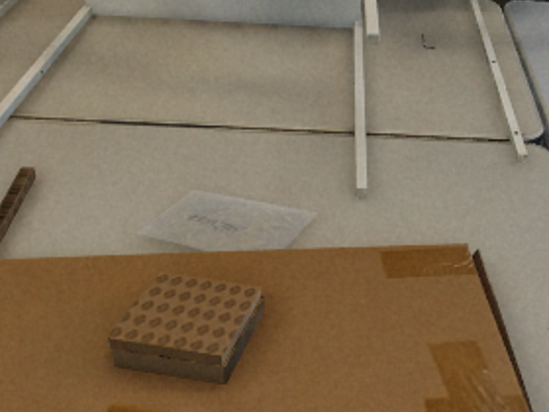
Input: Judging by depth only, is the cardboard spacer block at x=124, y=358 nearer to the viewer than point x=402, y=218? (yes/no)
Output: yes
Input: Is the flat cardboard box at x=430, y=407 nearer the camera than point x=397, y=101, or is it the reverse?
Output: flat cardboard box at x=430, y=407
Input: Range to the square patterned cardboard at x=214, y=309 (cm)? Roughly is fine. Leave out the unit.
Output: 73
